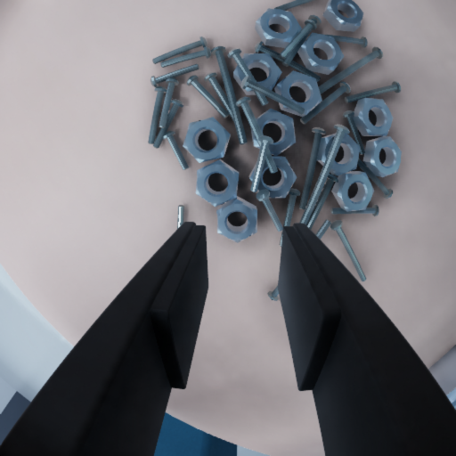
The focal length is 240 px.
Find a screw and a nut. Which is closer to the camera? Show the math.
Screw: at (218, 51), depth ~ 8.3 cm
Nut: at (250, 224), depth ~ 10.4 cm
Depths: 8.3 < 10.4
Closer: screw
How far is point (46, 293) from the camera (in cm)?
13.9
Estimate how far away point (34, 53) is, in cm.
8.3
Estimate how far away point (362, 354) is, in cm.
2.3
